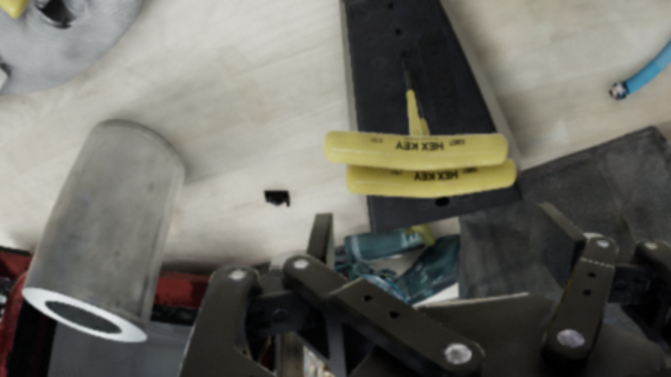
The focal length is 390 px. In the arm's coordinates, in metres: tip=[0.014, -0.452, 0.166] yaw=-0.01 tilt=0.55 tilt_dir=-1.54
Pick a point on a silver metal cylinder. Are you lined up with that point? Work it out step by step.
Silver metal cylinder: at (128, 168)
Where the gripper would land: (405, 78)
Error right in the picture ≈ -0.203 m
Error up in the picture ≈ -0.052 m
Picture right, in the arm's axes = (cos(yaw), sin(yaw)) = (cos(-0.01), sin(-0.01)) = (1.000, -0.010)
Picture up, in the arm's axes = (-sin(yaw), cos(yaw)) = (0.010, 1.000)
Move = error right × picture right + error up × picture up = -0.203 × (1.000, -0.010) + (-0.052) × (0.010, 1.000) = (-0.204, -0.050) m
Goal = tip + move = (0.014, -0.452) + (-0.204, -0.050) = (-0.190, -0.502) m
Length of the move = √((-0.204)² + (-0.050)²) = 0.210 m
Lined up (within 0.02 m)? 0.210 ≥ 0.02, so no
